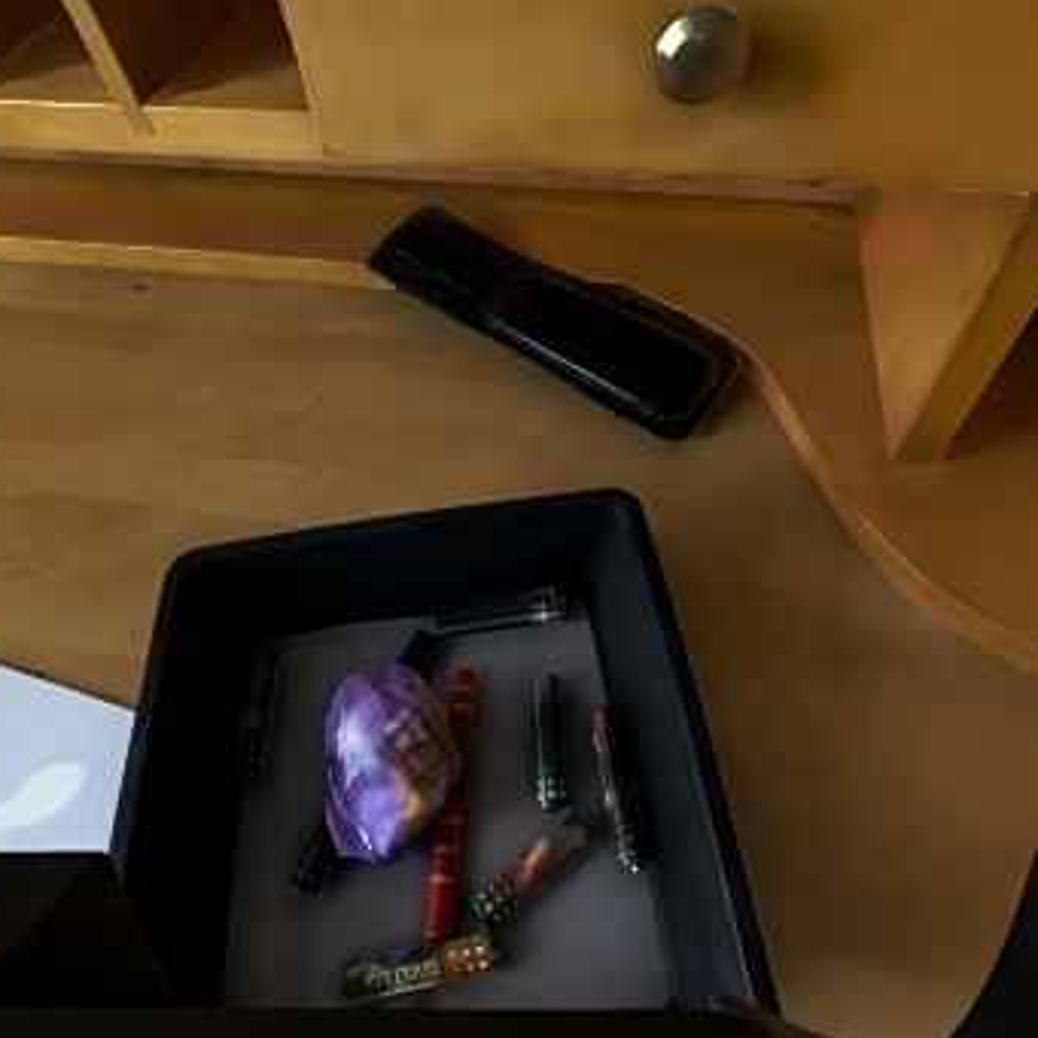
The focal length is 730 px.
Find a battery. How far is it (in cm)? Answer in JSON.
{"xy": [452, 619], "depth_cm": 27.8}
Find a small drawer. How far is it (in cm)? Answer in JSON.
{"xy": [476, 13], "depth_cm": 17.6}
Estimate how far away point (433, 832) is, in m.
0.245
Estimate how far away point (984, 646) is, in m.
0.275
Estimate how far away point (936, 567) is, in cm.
27.8
